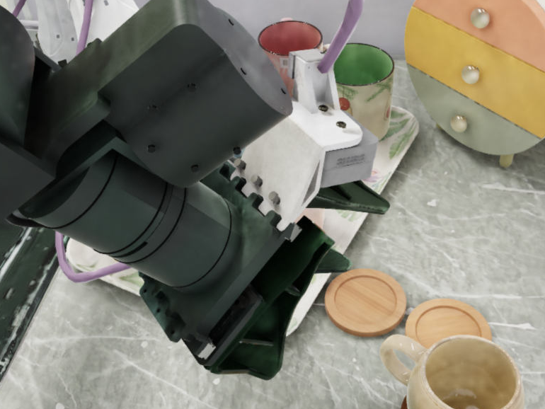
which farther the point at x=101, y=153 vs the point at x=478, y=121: point at x=478, y=121
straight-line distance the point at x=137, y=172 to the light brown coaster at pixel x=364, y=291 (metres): 0.52
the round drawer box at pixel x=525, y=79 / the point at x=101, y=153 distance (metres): 0.65
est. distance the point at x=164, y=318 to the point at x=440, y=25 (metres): 0.63
